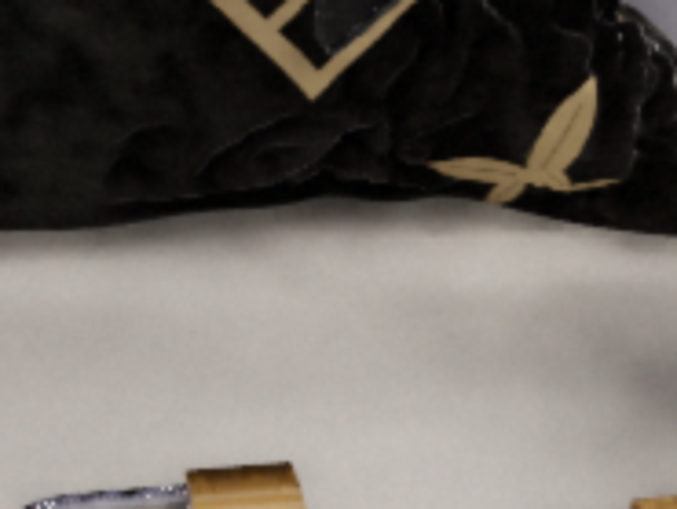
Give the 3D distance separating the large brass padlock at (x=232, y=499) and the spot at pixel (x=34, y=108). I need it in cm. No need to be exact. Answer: The distance is about 26 centimetres.
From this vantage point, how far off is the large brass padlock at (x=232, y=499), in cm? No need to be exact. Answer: 50 centimetres from the camera.
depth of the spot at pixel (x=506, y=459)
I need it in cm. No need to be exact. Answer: Maybe 56 centimetres.
